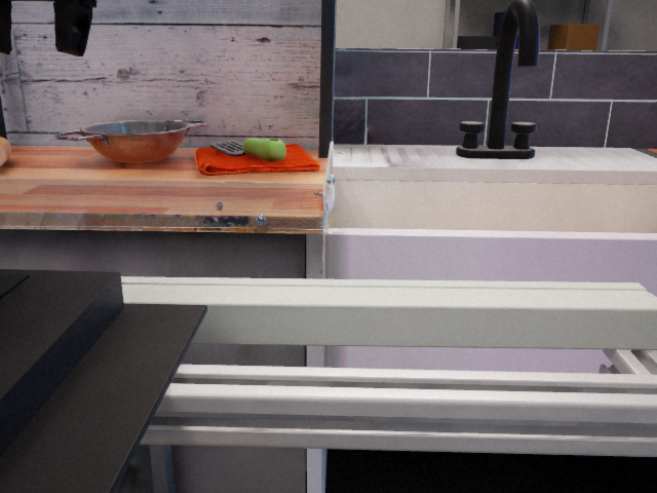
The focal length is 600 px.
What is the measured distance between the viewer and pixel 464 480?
63.8 centimetres

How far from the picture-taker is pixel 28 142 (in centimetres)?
62.7

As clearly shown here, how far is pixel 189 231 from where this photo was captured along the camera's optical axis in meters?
0.393

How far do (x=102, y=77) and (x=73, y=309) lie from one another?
1.511 ft

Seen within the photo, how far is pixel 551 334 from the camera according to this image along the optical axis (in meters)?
0.261

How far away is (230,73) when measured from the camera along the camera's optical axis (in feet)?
1.966

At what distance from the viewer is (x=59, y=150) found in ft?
1.984

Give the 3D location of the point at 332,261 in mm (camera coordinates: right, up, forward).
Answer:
(2, -10, 398)

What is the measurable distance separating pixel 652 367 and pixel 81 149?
0.546 meters

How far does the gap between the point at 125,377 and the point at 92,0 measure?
1.154ft

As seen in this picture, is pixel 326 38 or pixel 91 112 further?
pixel 91 112

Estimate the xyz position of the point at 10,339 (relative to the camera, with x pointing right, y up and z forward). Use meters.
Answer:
(-0.099, -0.029, 0.188)

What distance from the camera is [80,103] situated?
61.3cm

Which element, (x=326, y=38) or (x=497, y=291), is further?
(x=326, y=38)

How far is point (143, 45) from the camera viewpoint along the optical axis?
59.3cm

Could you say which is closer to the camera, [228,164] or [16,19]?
[228,164]

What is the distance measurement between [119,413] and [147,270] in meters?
0.254
